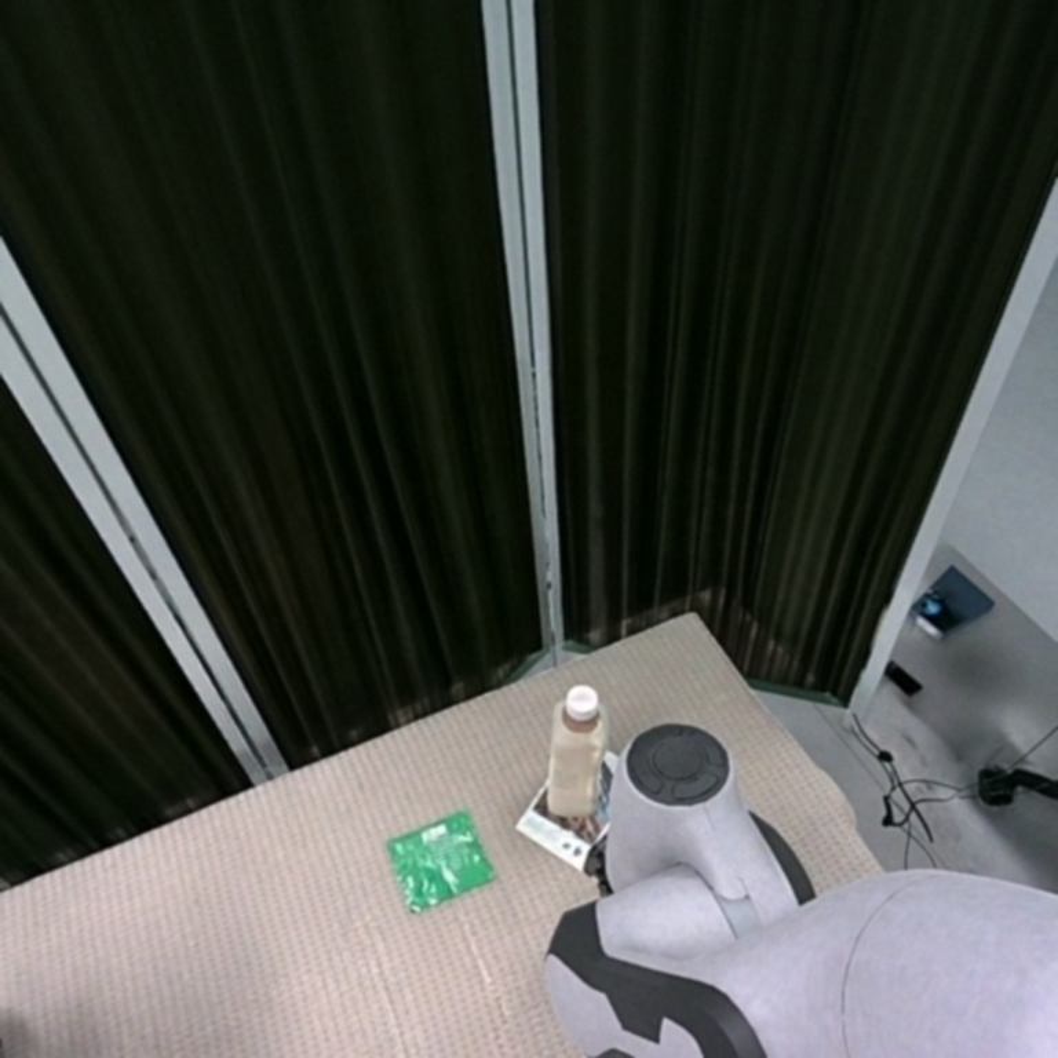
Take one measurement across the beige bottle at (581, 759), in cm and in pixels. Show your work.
Physical span ~ 5.2 cm
Edges: (551, 757), (601, 761)
Span in pixels = sqrt((601 - 551)**2 + (761 - 757)**2) = 50 px
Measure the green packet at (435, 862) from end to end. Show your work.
Physical span ~ 9.8 cm
Edges: (398, 877), (482, 844)
Span in pixels = sqrt((482 - 398)**2 + (877 - 844)**2) = 90 px
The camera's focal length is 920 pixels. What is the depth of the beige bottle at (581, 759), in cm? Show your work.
Depth = focal length * physical span / span in pixels = 920 * 5.2 / 50 = 95.7 cm
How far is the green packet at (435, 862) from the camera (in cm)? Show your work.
Depth = focal length * physical span / span in pixels = 920 * 9.8 / 90 = 100.2 cm
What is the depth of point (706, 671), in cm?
117.0
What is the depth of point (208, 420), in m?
1.035
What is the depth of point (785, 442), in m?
1.418
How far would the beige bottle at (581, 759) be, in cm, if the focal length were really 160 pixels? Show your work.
Depth = focal length * physical span / span in pixels = 160 * 5.2 / 50 = 16.6 cm
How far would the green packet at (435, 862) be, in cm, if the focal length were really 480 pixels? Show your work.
Depth = focal length * physical span / span in pixels = 480 * 9.8 / 90 = 52.3 cm
